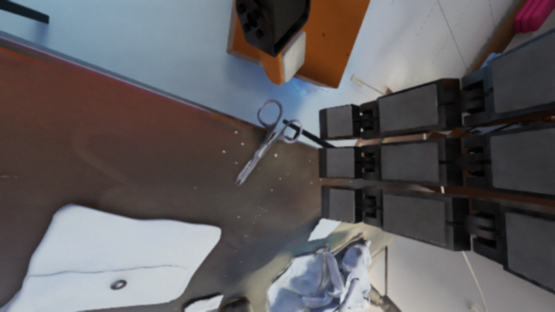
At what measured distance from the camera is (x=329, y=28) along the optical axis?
2.411ft

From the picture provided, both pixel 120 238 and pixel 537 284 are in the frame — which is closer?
pixel 537 284

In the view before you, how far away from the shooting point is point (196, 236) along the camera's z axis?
0.593 ft

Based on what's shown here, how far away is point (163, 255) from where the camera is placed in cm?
17.5

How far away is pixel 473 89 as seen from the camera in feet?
0.312

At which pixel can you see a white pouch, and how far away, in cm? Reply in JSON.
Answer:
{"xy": [142, 257], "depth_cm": 16.6}

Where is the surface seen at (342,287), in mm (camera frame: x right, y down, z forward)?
(119, 240, 295)

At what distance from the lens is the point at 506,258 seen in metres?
0.077

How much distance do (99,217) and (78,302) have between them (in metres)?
0.100

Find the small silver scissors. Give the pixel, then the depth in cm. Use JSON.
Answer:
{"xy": [251, 162], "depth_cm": 17.1}

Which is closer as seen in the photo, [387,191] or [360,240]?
[387,191]

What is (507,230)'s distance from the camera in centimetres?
7.5

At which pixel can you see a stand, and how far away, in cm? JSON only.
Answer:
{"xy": [379, 300], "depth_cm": 41.8}

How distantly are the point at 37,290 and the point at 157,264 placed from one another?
7.8cm

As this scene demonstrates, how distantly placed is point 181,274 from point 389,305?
0.504 m

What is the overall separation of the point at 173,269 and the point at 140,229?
0.073 metres

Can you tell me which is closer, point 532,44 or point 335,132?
point 532,44

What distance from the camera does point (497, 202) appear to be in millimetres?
86

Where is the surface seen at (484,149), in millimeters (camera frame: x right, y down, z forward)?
(117, -4, 92)

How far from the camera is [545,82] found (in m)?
0.064
